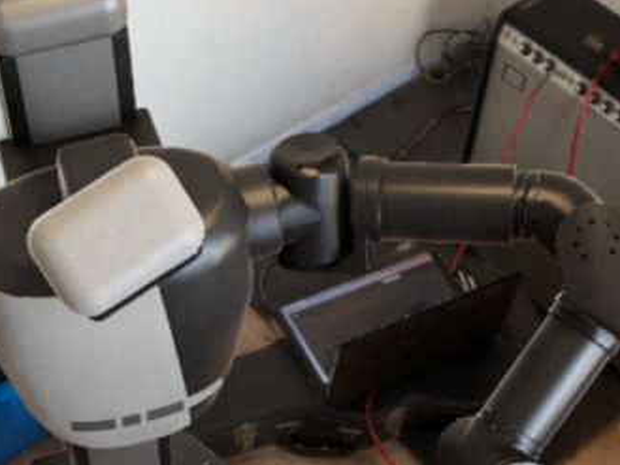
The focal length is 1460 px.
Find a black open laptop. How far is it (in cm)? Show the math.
Pixel: (345, 358)
Edge pixels: (296, 361), (522, 271)
Size in pixels = √((522 − 296)² + (361 − 271)²) = 243 px
True size ≈ 46.9 cm
Depth = focal length × true size / size in pixels = 1460 × 46.9 / 243 = 281.8 cm
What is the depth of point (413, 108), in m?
3.47
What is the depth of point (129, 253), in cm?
135.9
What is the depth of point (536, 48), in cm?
300.0
